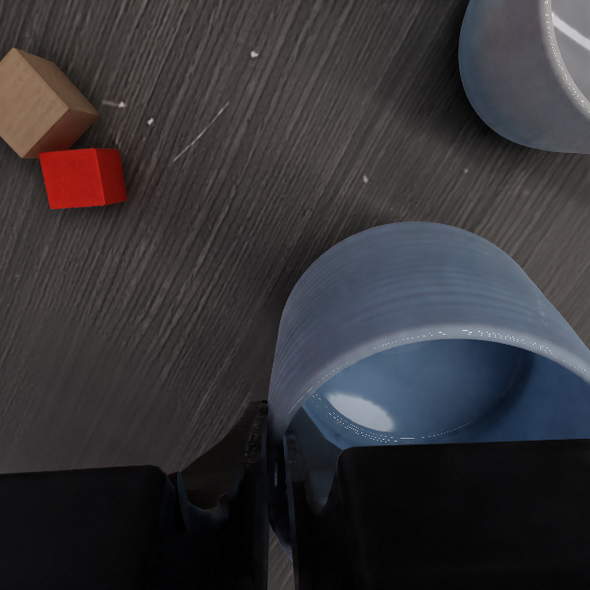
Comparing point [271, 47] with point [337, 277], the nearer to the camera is point [337, 277].
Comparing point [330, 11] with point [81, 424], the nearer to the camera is point [330, 11].
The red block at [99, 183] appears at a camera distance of 19.9cm.
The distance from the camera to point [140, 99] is 21.3cm.
